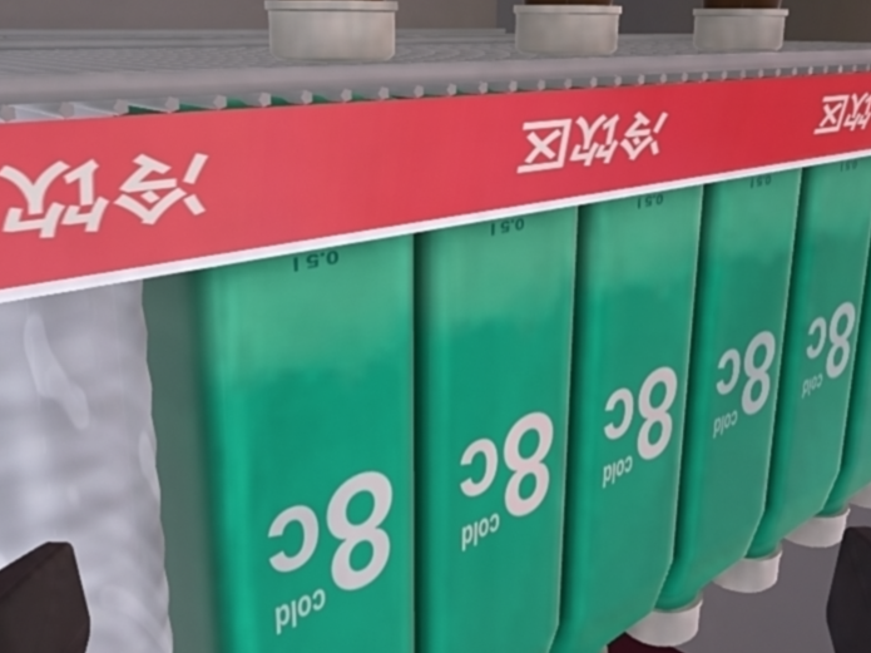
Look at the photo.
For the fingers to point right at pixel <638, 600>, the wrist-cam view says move down.
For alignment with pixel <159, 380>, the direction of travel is left.
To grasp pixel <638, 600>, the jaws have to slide right.
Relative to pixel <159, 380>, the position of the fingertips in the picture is lower.
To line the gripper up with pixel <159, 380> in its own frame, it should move 0.065 m left and 0.033 m down.
